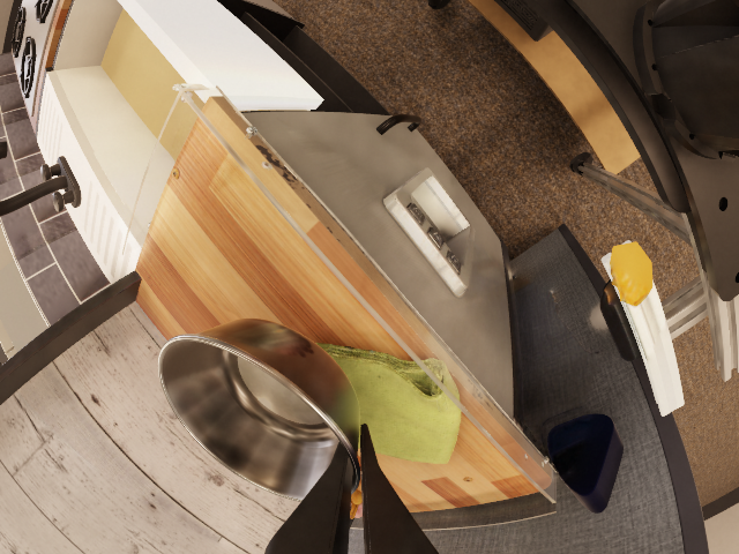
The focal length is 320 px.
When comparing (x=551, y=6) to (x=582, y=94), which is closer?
(x=551, y=6)

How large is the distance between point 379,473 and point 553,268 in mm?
528

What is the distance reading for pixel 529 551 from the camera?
18.7 centimetres

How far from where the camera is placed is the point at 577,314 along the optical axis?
38.3cm

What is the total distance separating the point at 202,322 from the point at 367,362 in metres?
0.154

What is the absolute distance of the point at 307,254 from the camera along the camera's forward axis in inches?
6.96

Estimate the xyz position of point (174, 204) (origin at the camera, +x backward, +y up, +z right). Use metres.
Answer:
(-0.197, 0.052, -0.140)

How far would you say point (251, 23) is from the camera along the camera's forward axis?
1.345 ft

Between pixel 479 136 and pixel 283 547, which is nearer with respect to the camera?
pixel 283 547

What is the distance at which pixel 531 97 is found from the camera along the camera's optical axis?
49.6 centimetres

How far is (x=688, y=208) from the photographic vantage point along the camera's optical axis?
0.087 metres

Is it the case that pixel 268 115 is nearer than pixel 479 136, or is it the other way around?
pixel 268 115

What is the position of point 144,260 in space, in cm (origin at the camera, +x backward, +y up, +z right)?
(-24.1, 1.5, -20.5)

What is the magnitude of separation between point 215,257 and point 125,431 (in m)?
0.194

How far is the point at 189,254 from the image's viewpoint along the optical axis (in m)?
0.213

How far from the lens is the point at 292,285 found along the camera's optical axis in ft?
0.626

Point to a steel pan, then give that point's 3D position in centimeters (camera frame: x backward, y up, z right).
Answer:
(284,411), at (-18.5, -8.5, -5.4)

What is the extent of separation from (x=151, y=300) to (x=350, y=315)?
0.221m
